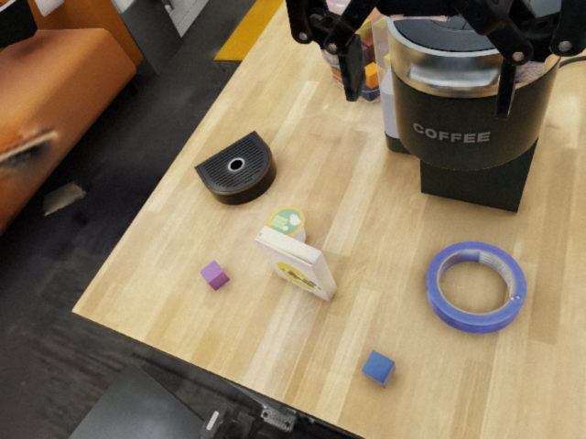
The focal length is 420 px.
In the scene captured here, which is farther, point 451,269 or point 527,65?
point 451,269

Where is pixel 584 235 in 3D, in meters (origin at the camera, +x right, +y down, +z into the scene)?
(0.340, 0.019, 0.485)

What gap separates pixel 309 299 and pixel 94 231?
1.537m

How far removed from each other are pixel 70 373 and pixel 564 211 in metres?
1.532

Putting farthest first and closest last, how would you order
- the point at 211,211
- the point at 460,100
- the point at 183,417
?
the point at 211,211 > the point at 183,417 > the point at 460,100

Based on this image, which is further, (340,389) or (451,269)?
(451,269)

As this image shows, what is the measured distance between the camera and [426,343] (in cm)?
46.5

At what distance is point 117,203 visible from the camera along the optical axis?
185.8cm

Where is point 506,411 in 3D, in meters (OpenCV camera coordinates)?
(0.210, 0.188, 0.409)

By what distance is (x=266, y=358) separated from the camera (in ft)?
1.652

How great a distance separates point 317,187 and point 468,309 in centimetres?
27.4

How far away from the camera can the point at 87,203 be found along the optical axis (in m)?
1.914

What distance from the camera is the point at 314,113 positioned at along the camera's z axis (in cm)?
72.9

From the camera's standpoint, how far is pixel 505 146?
0.320m

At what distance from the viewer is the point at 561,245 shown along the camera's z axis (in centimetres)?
48.5

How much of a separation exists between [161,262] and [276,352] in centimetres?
24.0

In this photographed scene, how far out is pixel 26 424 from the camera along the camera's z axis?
1365 millimetres
